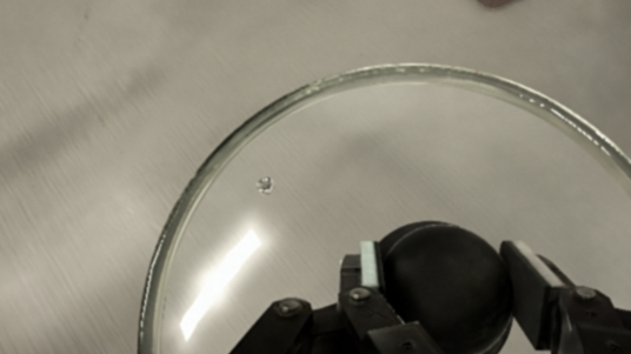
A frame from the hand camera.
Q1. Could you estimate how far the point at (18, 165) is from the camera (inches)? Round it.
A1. 17 inches

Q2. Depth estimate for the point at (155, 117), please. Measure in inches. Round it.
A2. 17 inches

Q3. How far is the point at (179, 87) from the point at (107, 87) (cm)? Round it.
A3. 7 centimeters

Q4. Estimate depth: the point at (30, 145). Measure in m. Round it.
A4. 0.43 meters

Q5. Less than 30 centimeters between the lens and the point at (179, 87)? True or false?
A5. False

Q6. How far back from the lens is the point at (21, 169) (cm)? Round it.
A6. 42 centimeters

